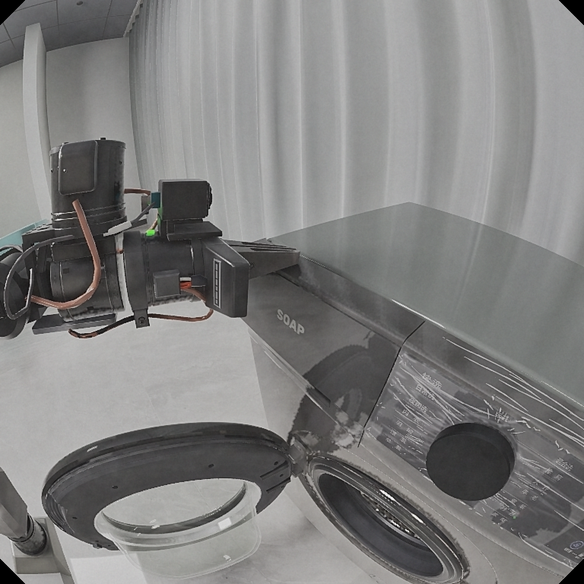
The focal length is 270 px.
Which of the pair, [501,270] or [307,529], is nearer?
[501,270]

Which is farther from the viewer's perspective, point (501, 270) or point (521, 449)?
point (501, 270)

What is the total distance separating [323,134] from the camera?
0.755 m

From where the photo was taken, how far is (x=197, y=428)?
0.284 m

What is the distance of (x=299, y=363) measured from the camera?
0.835ft

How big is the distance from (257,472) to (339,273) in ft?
1.084

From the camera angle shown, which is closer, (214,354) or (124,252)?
(124,252)

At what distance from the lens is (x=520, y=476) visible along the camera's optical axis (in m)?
0.098

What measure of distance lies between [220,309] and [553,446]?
0.234 metres

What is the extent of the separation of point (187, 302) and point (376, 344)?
1.757 metres

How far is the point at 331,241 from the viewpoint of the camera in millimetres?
315

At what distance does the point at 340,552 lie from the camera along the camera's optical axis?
1.792 feet

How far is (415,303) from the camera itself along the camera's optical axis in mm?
201

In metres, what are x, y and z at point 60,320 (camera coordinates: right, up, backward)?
(-0.184, -0.023, -0.161)

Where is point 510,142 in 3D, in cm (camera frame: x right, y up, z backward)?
(46.4, 31.7, -38.4)

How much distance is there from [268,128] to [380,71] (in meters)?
0.461

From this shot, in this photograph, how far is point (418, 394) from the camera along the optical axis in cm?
15.7
